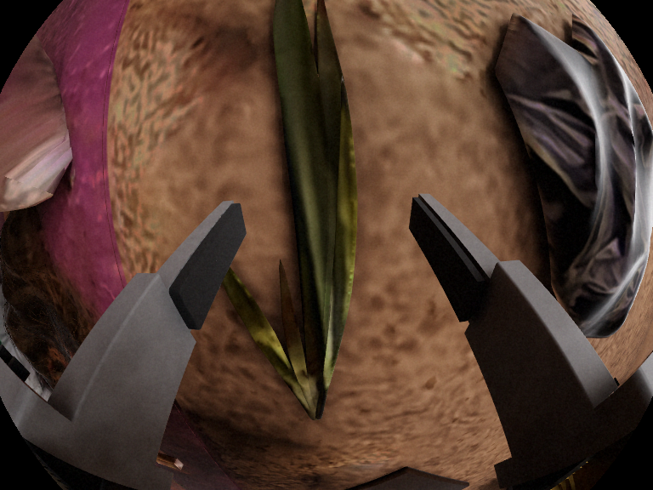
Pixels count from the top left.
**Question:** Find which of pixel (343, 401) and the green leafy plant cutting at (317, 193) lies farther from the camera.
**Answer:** pixel (343, 401)

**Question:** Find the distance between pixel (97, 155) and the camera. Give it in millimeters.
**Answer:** 133 mm

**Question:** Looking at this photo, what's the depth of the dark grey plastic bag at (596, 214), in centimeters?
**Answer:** 9.1 cm

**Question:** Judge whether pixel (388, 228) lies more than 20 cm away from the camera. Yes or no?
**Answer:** no

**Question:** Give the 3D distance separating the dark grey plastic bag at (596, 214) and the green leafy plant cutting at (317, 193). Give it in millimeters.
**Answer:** 187 mm

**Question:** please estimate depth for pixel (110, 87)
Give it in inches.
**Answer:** 4.7 in

